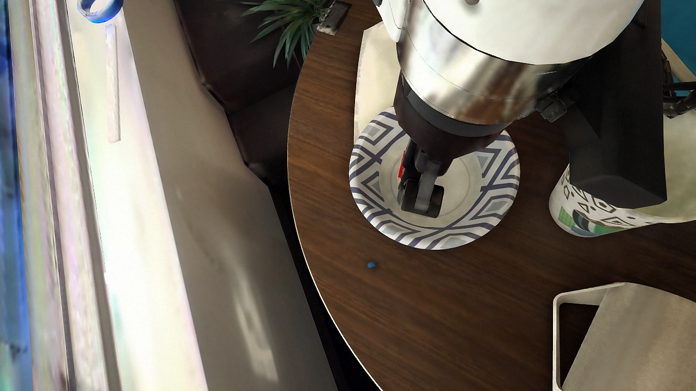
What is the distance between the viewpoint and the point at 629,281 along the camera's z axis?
31.9cm

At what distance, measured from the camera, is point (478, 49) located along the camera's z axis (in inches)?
5.18

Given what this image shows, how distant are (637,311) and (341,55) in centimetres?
38.5

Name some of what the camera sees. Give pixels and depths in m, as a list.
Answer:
- thin stick [111, 121]: 0.720 m
- potted plant [306, 19]: 1.103 m
- blue tape roll [108, 15]: 0.815 m

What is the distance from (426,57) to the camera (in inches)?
6.09

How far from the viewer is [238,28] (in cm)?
112.6

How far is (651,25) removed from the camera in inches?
7.97

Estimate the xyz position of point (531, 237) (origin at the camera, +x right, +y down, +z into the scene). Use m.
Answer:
(0.174, 0.039, 0.345)

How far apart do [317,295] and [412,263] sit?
1112mm

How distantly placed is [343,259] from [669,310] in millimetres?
253

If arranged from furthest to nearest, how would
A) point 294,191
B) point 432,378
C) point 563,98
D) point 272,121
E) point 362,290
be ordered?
point 272,121 → point 294,191 → point 362,290 → point 432,378 → point 563,98

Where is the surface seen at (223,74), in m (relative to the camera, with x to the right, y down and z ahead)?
(-0.376, -0.366, 1.100)

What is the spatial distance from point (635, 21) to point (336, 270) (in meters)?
0.292

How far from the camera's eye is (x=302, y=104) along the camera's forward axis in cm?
43.9

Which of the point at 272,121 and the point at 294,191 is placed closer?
the point at 294,191

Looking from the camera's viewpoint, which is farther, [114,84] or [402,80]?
[114,84]

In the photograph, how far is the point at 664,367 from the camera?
9.11 inches

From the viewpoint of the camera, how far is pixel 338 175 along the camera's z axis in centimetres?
40.0
